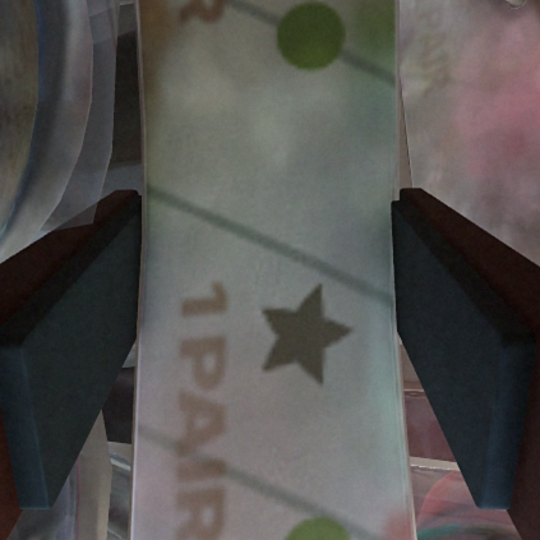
camera-to-point at [102, 244] distance (inches): 3.1
the point at [455, 349] depth from viewpoint (inches): 2.6
sensor-to-point at [84, 249] distance (inches): 3.0
the point at [457, 235] observed depth (inches): 3.1
depth order the point at [450, 213] vs the point at [36, 507] - farther: point at [450, 213]
3D dist the point at [457, 235] to the point at [84, 249] (inches): 1.9
